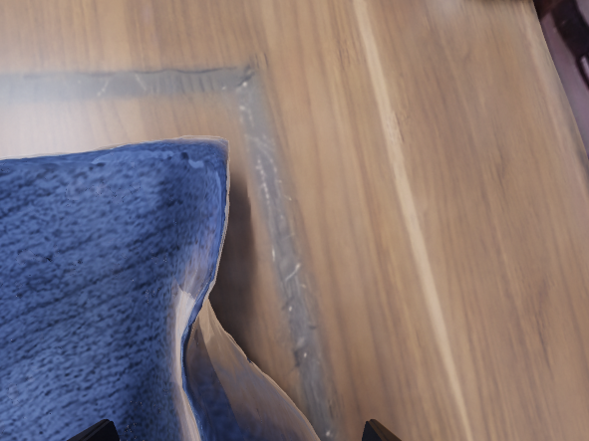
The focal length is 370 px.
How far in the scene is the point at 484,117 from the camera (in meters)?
0.307

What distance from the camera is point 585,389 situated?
290mm

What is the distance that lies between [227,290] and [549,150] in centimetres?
28.6

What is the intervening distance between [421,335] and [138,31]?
0.890ft

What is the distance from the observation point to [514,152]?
31.0cm

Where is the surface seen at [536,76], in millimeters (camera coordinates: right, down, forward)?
(205, -123, 333)

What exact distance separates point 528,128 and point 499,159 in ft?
0.143

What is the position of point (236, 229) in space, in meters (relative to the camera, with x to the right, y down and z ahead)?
(-0.036, 0.006, 0.230)

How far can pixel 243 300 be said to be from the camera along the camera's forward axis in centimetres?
22.4

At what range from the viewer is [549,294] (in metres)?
0.296

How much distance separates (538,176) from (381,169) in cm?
14.1

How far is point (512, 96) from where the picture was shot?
0.321 meters

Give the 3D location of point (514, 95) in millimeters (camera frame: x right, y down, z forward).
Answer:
(180, -103, 321)

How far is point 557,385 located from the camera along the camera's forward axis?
283mm

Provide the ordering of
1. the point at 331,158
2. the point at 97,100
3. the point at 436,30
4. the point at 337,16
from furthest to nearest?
the point at 436,30 > the point at 337,16 > the point at 331,158 > the point at 97,100

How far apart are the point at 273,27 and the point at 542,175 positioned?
0.242 metres

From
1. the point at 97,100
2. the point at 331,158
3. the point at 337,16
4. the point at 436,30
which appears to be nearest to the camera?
the point at 97,100

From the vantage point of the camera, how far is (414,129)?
28.4cm

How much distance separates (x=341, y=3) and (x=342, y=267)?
0.647 ft

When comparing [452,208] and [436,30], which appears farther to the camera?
[436,30]

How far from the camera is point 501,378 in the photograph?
270 millimetres

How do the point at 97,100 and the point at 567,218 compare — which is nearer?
the point at 97,100
